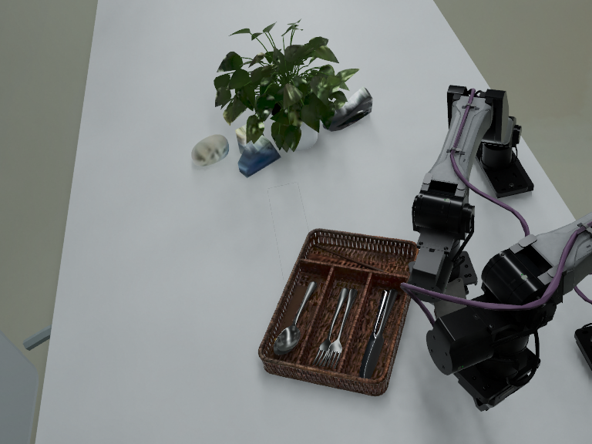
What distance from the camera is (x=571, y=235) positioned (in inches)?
29.38

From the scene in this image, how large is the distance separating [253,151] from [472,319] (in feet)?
3.130

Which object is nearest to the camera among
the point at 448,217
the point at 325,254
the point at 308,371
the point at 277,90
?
the point at 448,217

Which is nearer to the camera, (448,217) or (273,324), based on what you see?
(448,217)

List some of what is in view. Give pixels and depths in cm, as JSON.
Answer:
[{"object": "potted plant", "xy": [293, 120], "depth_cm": 155.3}, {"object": "silver fork", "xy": [340, 301], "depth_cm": 130.9}, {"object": "silver knife", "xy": [371, 339], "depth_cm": 124.2}, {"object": "silver spoon", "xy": [290, 341], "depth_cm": 126.0}, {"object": "brown wicker cutlery tray", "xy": [352, 343], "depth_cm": 123.3}]

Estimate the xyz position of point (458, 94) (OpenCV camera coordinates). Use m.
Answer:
(0.265, -0.208, 1.076)

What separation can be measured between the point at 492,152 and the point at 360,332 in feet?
1.637

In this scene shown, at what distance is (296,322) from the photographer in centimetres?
127.6

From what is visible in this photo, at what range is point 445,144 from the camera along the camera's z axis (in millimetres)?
1025

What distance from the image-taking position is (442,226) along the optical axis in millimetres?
964

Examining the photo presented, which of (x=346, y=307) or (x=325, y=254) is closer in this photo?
(x=346, y=307)

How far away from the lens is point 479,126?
1037mm

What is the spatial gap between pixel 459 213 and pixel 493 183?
530mm

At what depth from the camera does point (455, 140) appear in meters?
1.015

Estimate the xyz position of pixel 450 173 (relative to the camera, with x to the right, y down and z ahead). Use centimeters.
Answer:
(23.1, -7.3, 98.7)

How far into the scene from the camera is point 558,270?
0.719 meters

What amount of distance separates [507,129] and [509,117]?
0.118 feet

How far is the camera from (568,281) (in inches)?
29.20
